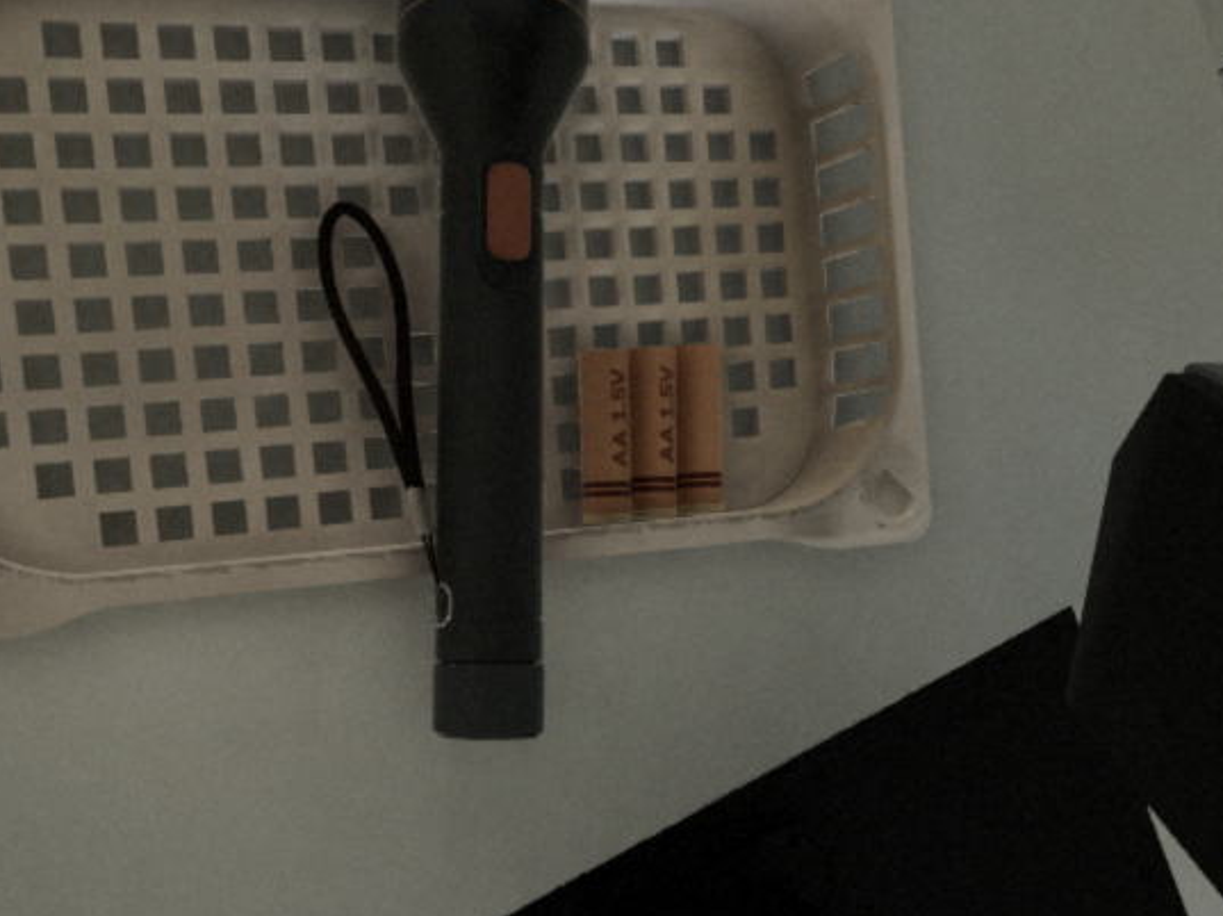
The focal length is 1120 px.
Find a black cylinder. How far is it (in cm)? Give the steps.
Pixel: (477, 702)
Opposite edges: (432, 701), (544, 701)
Span in pixels = 544 - 432 = 112 px
True span ~ 2.7 cm
Distance from the camera = focal length * true span / span in pixels = 1120 * 2.7 / 112 = 27.0 cm
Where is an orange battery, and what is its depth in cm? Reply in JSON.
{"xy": [593, 386], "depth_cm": 31.8}
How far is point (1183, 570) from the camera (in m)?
0.066
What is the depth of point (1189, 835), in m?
0.065
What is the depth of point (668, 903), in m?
0.490
